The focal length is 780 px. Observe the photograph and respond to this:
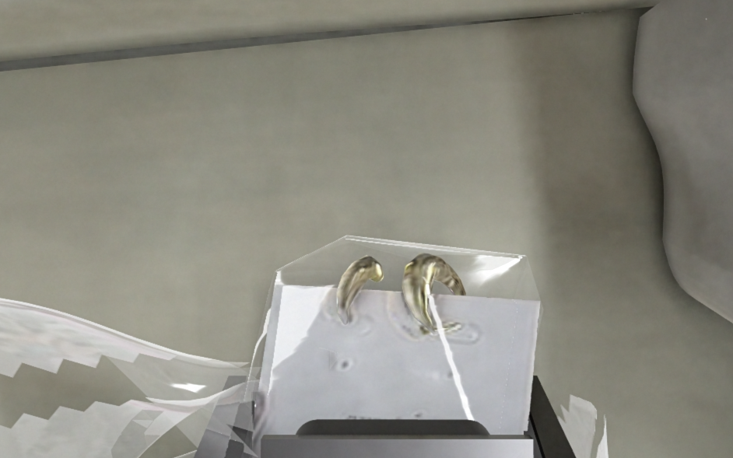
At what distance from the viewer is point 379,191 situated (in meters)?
0.207

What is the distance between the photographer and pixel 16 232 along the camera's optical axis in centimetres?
21.1

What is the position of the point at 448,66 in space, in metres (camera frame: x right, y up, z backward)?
(0.021, 0.042, -0.203)

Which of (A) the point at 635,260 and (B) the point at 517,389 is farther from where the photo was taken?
(A) the point at 635,260

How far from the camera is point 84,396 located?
0.710ft

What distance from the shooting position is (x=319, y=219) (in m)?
0.209

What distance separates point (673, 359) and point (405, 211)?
0.275ft

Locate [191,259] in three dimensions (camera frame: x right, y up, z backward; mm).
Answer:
(-47, -8, -211)

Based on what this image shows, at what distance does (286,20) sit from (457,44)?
45 mm

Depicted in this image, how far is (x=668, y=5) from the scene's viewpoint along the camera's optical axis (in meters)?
0.176

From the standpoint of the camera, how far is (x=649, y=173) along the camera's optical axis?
205 millimetres

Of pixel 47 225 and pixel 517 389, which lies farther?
pixel 47 225

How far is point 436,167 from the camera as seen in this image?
20.6cm

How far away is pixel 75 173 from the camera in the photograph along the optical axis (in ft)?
0.683

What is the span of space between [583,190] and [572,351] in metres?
0.044

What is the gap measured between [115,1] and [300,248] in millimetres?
81

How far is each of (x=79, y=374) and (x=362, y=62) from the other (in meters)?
0.115

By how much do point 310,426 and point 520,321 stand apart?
3.10 inches

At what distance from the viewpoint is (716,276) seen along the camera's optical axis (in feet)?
0.570

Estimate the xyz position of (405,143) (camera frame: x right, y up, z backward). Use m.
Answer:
(0.010, 0.023, -0.205)

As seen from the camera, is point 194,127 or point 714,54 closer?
point 714,54
